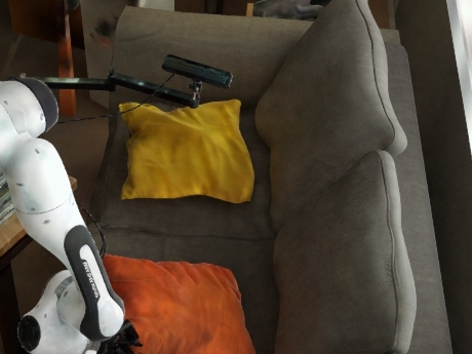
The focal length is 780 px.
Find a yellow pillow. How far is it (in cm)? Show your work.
Position in the image: (166, 170)
Endpoints: (127, 149), (248, 151)
Size in pixels = √((248 − 127)² + (151 − 149)²) = 121 px
Actual size ≈ 37.7 cm
Distance from the camera = focal length × actual size / size in pixels = 780 × 37.7 / 121 = 243.0 cm
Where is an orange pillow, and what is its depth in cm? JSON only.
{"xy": [194, 315], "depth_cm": 187.8}
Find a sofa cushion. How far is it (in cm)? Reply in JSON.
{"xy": [350, 262], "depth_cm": 176.7}
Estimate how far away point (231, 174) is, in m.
2.356
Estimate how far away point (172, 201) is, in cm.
241.5
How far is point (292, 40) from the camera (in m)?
2.513
